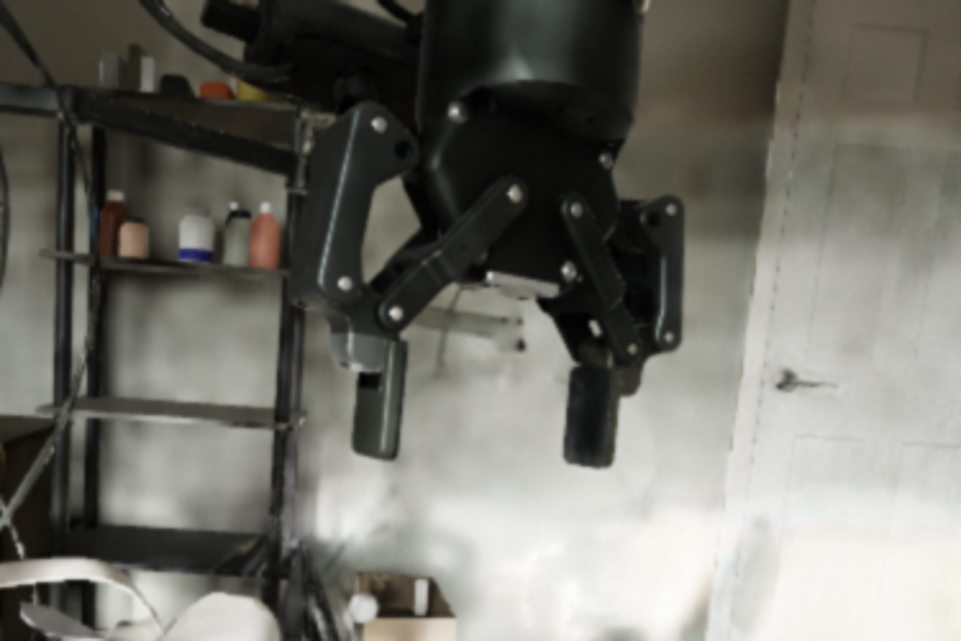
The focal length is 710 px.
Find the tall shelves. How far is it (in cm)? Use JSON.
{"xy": [116, 547], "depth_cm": 180.6}
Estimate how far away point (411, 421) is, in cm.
200.8
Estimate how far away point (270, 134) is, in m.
1.807
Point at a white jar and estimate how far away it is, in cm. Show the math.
Location: (196, 226)
Endpoints: (197, 208), (197, 260)
Apparent size = 260 − 208 = 52 px
Physical size ≈ 12.1 cm
Distance = focal length × physical size ÷ apparent size = 710 × 12.1 ÷ 52 = 165.2 cm
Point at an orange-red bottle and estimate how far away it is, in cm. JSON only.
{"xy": [270, 232], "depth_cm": 168.2}
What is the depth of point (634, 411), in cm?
202.4
